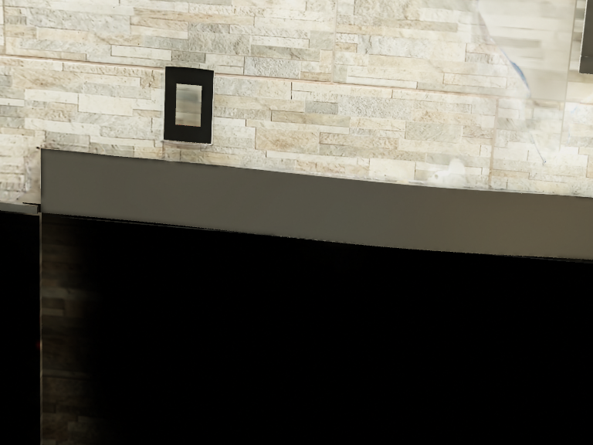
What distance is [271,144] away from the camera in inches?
119.50

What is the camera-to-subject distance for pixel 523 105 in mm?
2960

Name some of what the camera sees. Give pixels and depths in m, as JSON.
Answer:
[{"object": "wall socket plate", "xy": [178, 76], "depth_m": 3.004}]

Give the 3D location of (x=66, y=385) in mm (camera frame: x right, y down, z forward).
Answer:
(-417, 297, 3250)

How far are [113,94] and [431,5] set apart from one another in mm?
559

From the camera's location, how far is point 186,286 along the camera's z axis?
3.151 meters

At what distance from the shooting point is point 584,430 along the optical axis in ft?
10.417

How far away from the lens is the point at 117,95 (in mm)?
3031

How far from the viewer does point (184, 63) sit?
2.996 metres

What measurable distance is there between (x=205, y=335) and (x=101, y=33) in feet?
1.887

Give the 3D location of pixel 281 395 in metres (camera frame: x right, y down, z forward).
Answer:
(-0.027, 0.311, 3.212)

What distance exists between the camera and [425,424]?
320.3cm

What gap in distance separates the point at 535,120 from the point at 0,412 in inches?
43.71

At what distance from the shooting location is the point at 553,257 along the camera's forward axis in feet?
10.038

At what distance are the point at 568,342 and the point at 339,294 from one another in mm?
408

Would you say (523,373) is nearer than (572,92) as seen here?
No

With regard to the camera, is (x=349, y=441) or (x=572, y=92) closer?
(x=572, y=92)
